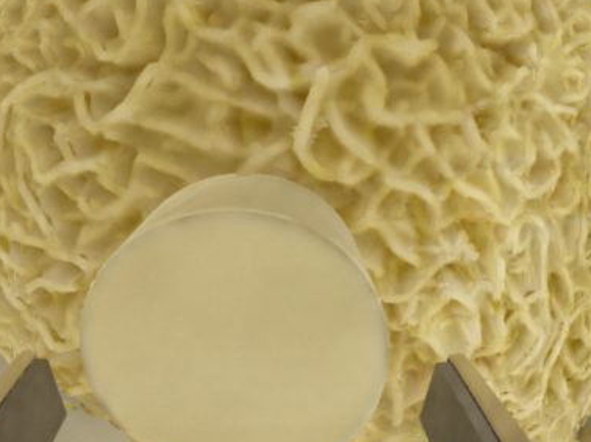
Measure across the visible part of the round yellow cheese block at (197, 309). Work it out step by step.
Physical size ~ 6.7 cm
Edge pixels: (90, 287), (389, 350)
Size in the image = sqrt((389 - 90)**2 + (350 - 287)**2) = 306 px
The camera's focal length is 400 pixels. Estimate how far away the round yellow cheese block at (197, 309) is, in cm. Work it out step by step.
Depth = focal length * physical size / size in the image = 400 * 6.7 / 306 = 8.8 cm
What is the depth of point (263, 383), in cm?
8.6
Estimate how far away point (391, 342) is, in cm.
13.3
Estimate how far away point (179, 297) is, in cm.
8.1
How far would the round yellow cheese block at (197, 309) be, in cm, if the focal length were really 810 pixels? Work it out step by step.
Depth = focal length * physical size / size in the image = 810 * 6.7 / 306 = 17.7 cm
